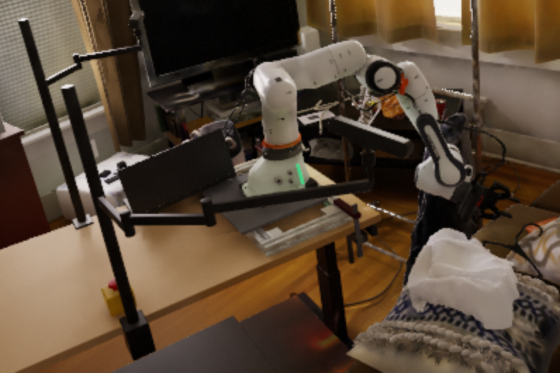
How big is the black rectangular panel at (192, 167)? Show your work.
Real span: about 35.5 cm
Opposite edges: (126, 195), (229, 153)
Span in pixels = sqrt((229 - 126)^2 + (195 - 153)^2) = 111 px
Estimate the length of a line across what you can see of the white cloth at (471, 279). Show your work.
Real span: about 28.7 cm
Opposite edges: (413, 265), (518, 291)
Span in pixels = sqrt((518 - 413)^2 + (291 - 265)^2) = 108 px
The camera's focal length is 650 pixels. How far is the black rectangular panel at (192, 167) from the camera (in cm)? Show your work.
Depth = focal length * real span / span in pixels = 650 * 35.5 / 111 = 207.9 cm
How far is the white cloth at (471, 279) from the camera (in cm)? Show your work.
Depth = focal length * real span / span in pixels = 650 * 28.7 / 108 = 172.7 cm
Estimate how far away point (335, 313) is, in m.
2.325
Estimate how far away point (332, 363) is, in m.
2.233
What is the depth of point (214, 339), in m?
2.288
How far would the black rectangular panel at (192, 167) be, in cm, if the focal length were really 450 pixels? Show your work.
Depth = focal length * real span / span in pixels = 450 * 35.5 / 111 = 143.9 cm
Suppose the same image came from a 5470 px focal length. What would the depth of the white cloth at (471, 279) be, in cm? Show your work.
Depth = focal length * real span / span in pixels = 5470 * 28.7 / 108 = 1453.6 cm
